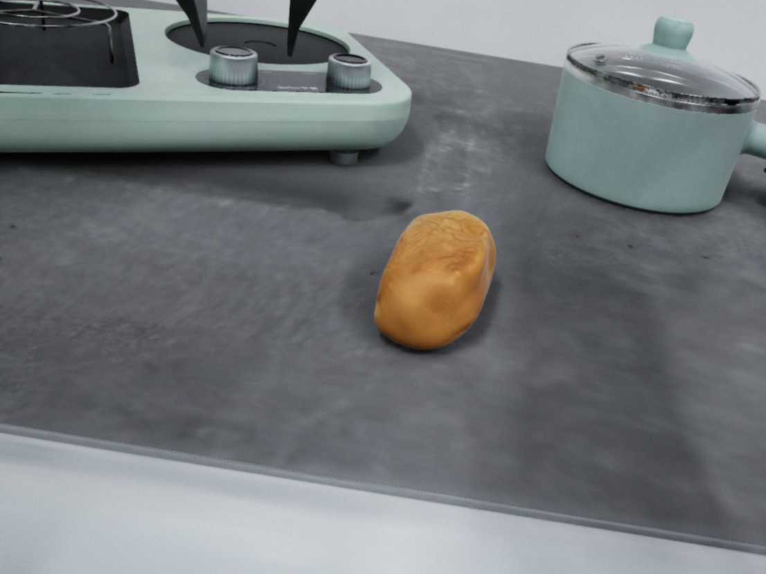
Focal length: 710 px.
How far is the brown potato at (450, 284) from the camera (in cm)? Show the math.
Physical size ≈ 5.3 cm
Edge pixels: (387, 262), (485, 297)
Apparent size = sqrt((485 - 387)^2 + (297 - 262)^2) = 104 px
Distance = focal length * physical size / apparent size = 710 * 5.3 / 104 = 36.2 cm
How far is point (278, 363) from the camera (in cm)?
32.9
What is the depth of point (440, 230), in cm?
35.9
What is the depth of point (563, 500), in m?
0.28
